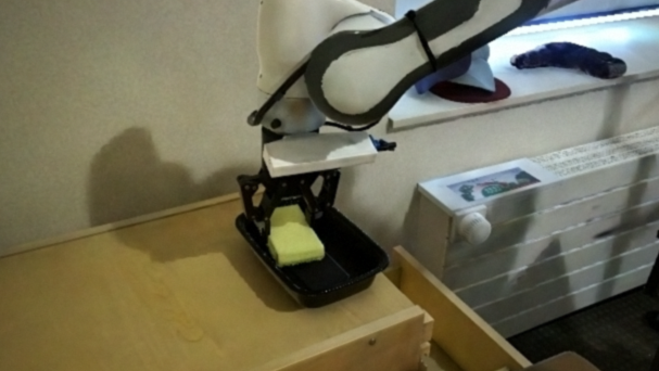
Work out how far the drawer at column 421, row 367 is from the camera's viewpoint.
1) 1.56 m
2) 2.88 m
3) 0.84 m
3
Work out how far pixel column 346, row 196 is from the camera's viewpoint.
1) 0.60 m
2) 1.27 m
2
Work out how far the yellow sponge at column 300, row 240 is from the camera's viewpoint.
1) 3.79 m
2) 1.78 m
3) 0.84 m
3
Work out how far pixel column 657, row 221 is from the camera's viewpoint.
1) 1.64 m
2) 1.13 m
1
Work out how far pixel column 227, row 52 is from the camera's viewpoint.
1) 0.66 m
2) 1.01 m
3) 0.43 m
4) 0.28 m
2
